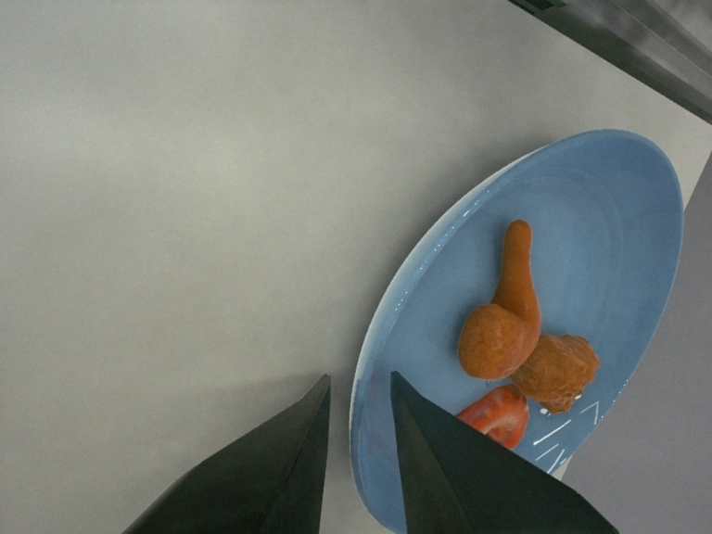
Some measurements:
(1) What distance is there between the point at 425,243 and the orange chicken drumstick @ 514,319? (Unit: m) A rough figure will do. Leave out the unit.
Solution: 0.07
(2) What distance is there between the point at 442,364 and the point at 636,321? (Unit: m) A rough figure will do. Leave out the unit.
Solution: 0.14
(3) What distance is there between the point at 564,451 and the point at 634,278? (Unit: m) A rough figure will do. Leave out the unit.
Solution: 0.12
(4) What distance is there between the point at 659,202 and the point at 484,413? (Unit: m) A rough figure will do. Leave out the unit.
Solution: 0.14
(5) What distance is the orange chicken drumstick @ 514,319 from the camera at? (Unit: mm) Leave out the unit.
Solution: 126
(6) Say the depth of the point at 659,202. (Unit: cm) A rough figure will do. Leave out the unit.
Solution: 14
